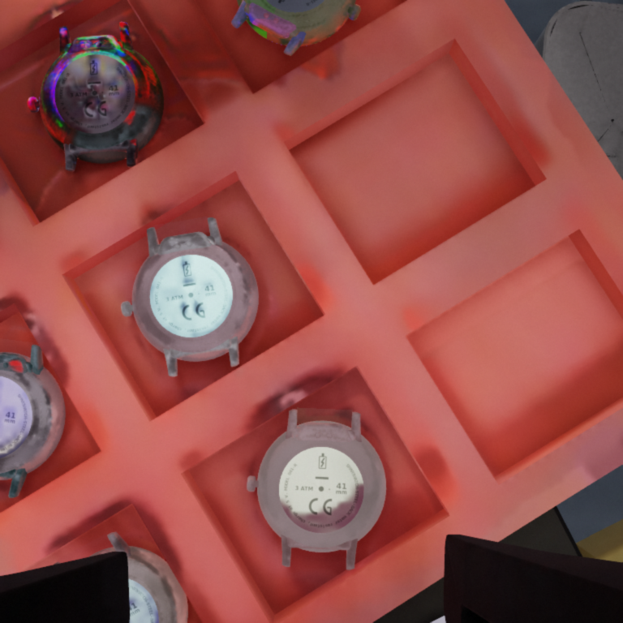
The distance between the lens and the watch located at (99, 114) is 0.25 m.
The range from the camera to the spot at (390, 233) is 0.26 m.
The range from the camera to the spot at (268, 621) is 0.24 m.
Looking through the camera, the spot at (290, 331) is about 0.25 m away.
